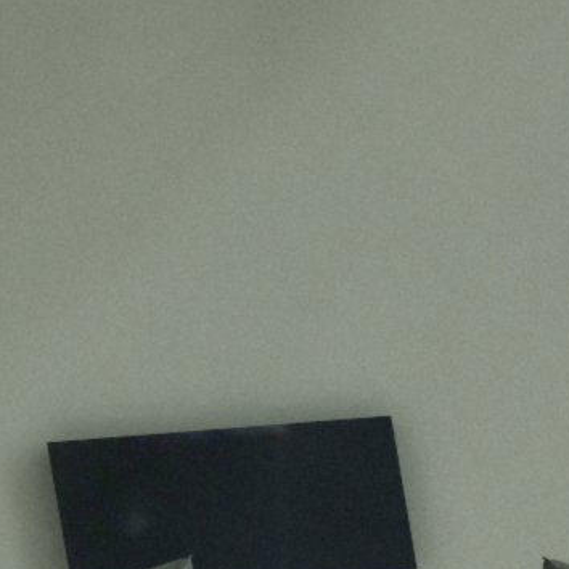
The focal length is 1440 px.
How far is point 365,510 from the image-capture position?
409 millimetres

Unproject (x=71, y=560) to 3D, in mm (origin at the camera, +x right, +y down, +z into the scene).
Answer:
(-59, 77, 400)

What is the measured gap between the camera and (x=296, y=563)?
40.5cm

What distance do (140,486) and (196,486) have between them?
1.6 cm

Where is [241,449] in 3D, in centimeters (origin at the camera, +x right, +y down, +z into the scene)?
(-1.2, 4.7, 41.0)

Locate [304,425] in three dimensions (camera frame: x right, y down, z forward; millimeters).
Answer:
(6, 40, 412)

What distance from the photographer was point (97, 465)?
0.41m

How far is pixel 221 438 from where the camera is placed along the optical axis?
410 millimetres

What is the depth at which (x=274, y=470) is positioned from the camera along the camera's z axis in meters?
0.41

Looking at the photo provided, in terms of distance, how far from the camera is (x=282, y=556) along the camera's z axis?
0.41 m

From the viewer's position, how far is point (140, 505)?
0.40 meters

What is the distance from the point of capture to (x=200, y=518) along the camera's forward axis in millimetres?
405

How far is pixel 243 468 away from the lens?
40.9 cm
